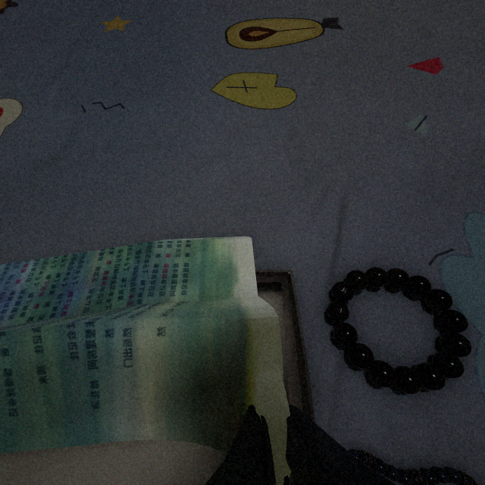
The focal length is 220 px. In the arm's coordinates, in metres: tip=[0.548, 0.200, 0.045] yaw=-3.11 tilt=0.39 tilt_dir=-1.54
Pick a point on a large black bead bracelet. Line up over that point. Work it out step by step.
Large black bead bracelet: at (373, 275)
Spot straight below the gripper: (255, 378)
Offset right in the picture ≈ 0.087 m
Offset up in the picture ≈ 0.067 m
Picture right, in the arm's axes = (cos(yaw), sin(yaw)) = (cos(-3.11), sin(-3.11)) = (-1.000, -0.032)
Picture up, in the arm's axes = (-sin(yaw), cos(yaw)) = (0.032, -1.000)
Move = offset right * picture right + offset up * picture up = 0.087 * (-1.000, -0.032) + 0.067 * (0.032, -1.000) = (-0.085, -0.070) m
New position = tip + move = (0.548, 0.200) + (-0.085, -0.070) = (0.463, 0.130) m
Distance to move = sqrt((-0.085)^2 + (-0.070)^2) = 0.110 m
Lined up to begin with (within 0.02 m)? 0.110 >= 0.02, so no
